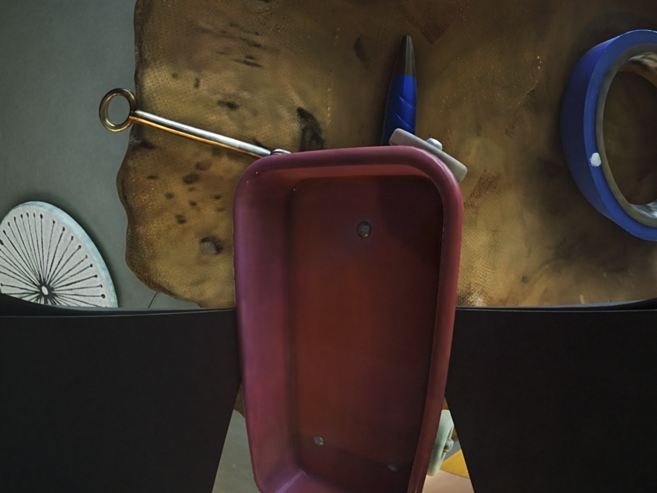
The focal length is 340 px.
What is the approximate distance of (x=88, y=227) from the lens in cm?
14.6

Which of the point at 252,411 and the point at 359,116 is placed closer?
the point at 252,411

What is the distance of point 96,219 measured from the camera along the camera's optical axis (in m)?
0.144

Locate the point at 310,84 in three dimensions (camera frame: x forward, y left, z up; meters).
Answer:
(0.102, 0.006, 0.053)

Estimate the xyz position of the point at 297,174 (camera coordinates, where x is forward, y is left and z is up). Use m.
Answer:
(0.077, 0.007, 0.016)

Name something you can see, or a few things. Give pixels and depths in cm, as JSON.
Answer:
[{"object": "blue tape roll", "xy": [592, 168], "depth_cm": 10.7}, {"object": "red wagon", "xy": [321, 361], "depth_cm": 8.8}]

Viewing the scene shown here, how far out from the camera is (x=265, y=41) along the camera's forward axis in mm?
91

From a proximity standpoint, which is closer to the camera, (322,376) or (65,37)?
(322,376)

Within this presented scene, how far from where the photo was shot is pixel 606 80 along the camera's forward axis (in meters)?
0.093

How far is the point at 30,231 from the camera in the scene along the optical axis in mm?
138

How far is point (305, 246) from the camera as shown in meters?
0.086

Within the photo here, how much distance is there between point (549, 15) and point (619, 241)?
11.5cm

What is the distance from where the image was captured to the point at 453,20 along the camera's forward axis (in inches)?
3.88

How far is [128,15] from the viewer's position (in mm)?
113

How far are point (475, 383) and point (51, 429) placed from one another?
0.225ft

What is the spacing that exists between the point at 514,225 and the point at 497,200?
0.014 m

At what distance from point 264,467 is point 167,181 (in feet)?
0.292

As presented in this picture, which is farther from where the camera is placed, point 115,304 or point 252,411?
point 115,304
